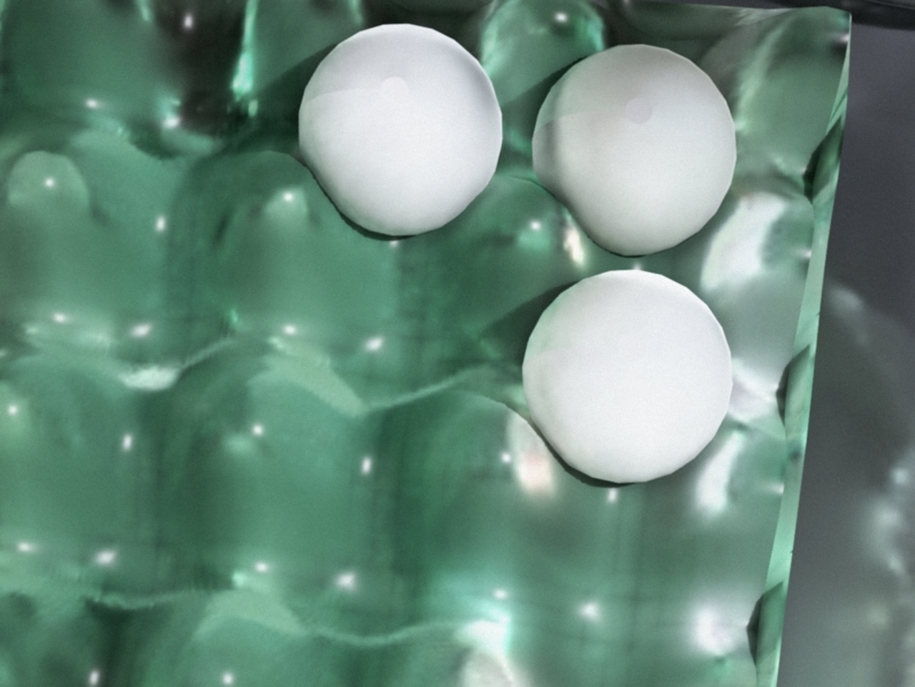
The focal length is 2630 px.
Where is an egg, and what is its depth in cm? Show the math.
Pixel: (661, 129)
Opposite edges: (569, 69), (708, 220)
Span in the image = √((708 - 569)² + (220 - 69)²) = 205 px
Real span ≈ 4.2 cm
Depth = focal length · real span / span in the image = 2630 · 4.2 / 205 = 53.9 cm
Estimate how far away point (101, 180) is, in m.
0.547
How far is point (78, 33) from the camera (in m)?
0.556
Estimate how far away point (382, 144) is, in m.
0.525
